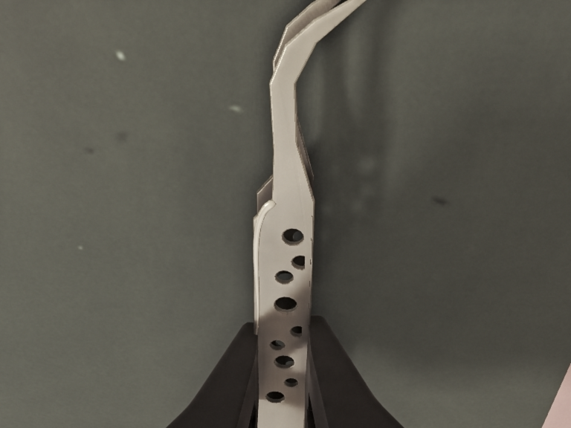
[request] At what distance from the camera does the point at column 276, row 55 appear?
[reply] 82 millimetres
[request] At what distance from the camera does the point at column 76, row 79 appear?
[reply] 98 millimetres
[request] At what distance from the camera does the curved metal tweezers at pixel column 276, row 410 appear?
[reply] 118 millimetres
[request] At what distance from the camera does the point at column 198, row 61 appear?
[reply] 95 millimetres
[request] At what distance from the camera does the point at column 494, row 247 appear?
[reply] 115 millimetres
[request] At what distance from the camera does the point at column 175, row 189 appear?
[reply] 109 millimetres
